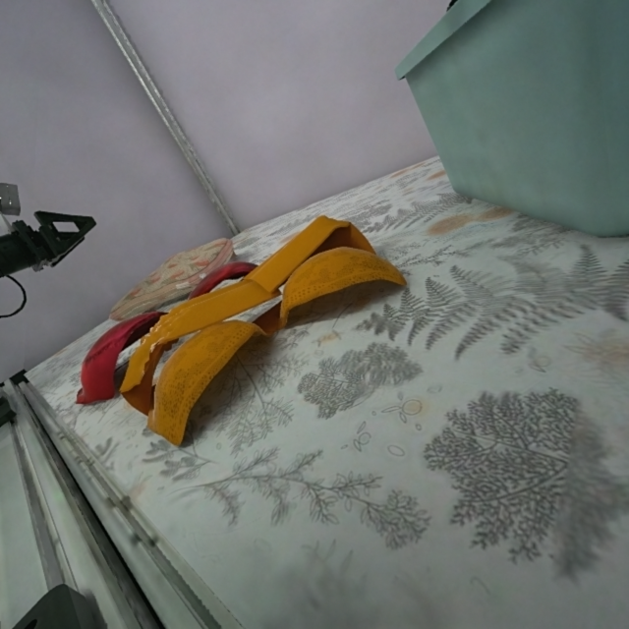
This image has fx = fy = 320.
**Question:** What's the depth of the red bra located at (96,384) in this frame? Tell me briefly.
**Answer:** The z-distance from the camera to the red bra located at (96,384) is 326 mm.

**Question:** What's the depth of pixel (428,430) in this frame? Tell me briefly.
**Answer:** The z-distance from the camera to pixel (428,430) is 133 mm.

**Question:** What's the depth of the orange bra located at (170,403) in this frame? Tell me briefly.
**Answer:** The z-distance from the camera to the orange bra located at (170,403) is 205 mm.

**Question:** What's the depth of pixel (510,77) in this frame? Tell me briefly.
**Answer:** The z-distance from the camera to pixel (510,77) is 185 mm.

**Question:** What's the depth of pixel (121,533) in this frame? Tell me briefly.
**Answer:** The z-distance from the camera to pixel (121,533) is 184 mm.

